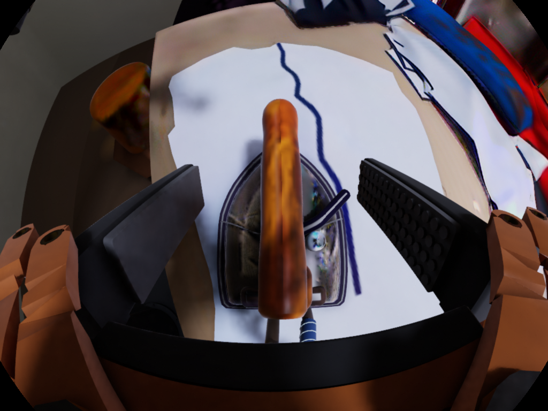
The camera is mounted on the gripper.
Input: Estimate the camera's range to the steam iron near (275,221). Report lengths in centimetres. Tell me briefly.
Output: Depth: 13.3cm.
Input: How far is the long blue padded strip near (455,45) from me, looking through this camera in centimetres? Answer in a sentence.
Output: That's 32.1cm.
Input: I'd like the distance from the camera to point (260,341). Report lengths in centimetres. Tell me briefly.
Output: Roughly 22.1cm from the viewpoint.
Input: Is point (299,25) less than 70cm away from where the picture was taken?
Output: yes
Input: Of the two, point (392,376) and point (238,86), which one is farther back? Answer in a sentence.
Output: Point (238,86) is the more distant one.
